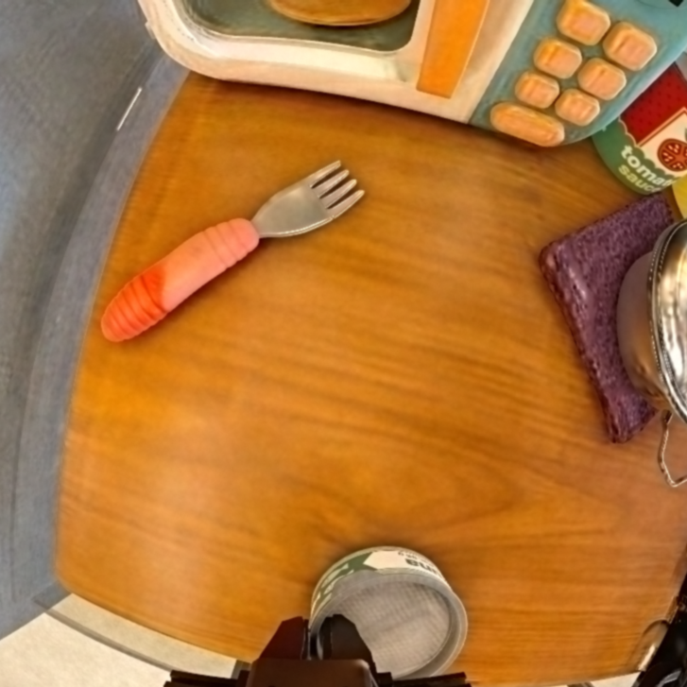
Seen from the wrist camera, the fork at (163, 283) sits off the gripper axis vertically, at 0.146 m up.
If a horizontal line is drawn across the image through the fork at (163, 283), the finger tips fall below it.
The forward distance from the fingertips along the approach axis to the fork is 0.007 m.
